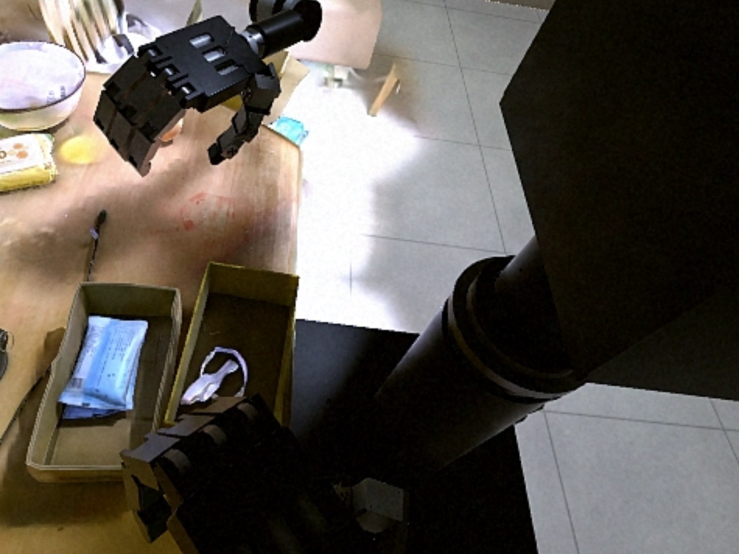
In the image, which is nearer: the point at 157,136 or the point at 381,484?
the point at 381,484

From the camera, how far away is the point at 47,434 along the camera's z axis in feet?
1.775

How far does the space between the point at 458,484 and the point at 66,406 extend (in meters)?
0.756

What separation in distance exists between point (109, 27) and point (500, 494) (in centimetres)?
137.7

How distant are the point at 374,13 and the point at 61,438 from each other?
7.103 ft

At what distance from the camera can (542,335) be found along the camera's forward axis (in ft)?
1.654

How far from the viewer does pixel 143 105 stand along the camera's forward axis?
56.5 centimetres

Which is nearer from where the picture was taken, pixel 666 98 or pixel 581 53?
pixel 666 98

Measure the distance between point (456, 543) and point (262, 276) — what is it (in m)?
0.653

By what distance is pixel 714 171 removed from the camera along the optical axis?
264 millimetres

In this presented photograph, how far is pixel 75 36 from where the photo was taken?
3.175 feet

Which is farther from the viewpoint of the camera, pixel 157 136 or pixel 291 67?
pixel 291 67

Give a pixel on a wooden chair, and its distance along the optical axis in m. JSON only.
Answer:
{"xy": [87, 5], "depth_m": 1.005}

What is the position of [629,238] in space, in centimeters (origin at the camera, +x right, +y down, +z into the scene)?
(14.6, -2.3, 31.4)

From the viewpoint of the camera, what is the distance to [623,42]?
0.338m

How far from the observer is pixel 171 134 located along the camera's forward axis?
0.854 m

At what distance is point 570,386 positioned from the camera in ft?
1.771

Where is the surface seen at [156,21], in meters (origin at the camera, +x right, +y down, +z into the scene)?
(-0.943, -1.125, 2.014)
